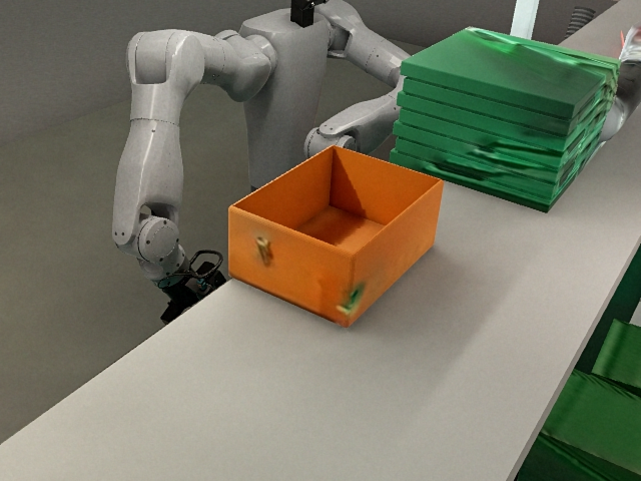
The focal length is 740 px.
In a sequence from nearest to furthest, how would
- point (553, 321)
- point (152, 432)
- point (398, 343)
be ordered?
point (152, 432), point (398, 343), point (553, 321)

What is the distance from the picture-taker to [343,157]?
1.063 m

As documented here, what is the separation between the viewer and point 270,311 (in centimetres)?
89.4

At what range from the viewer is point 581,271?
101.4 centimetres

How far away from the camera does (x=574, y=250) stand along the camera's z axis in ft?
3.478

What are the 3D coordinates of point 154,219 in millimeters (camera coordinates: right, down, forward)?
(-276, -34, 1227)

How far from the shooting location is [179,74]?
4.103ft

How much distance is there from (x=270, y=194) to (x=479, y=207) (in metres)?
0.365

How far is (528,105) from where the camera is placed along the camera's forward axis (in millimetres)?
1090

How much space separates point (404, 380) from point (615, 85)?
778mm

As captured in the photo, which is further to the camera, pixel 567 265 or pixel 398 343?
pixel 567 265

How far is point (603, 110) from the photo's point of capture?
126.6 centimetres

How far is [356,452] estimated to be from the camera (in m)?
0.712

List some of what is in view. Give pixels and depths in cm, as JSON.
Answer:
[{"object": "orange storage box", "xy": [357, 201], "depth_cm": 108.3}]

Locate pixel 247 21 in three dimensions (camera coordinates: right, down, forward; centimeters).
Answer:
(-16.2, -48.8, 164.5)

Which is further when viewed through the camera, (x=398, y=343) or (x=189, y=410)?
(x=398, y=343)

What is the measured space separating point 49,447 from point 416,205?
50.2cm

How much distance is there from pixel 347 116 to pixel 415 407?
945mm
